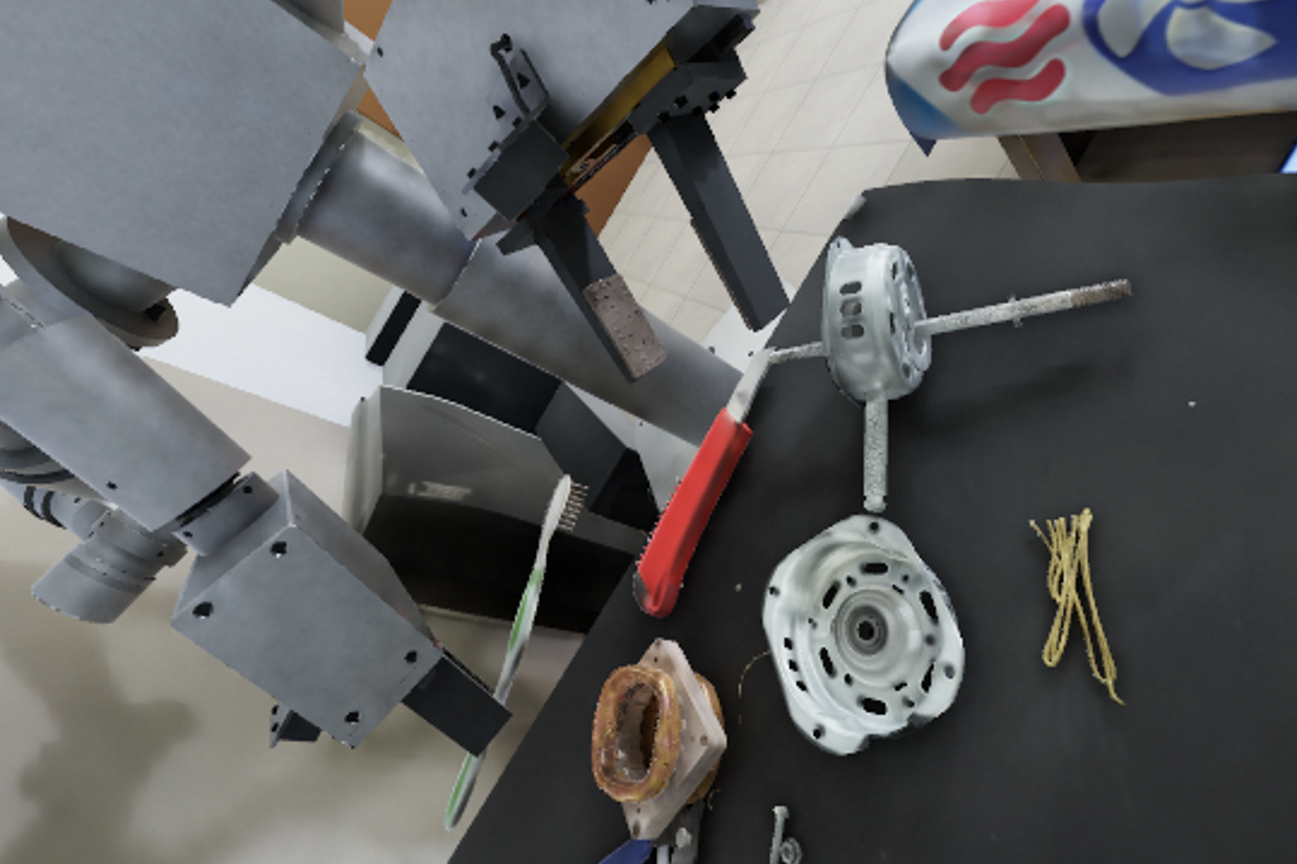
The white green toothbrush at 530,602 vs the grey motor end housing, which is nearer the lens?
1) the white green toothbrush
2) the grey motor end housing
2) the grey motor end housing

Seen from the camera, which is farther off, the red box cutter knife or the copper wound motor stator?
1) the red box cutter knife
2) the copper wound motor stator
1) the red box cutter knife

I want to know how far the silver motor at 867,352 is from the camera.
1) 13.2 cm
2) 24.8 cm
2) 24.8 cm

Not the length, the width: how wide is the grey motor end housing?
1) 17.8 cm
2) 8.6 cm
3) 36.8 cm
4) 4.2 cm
2) 8.6 cm

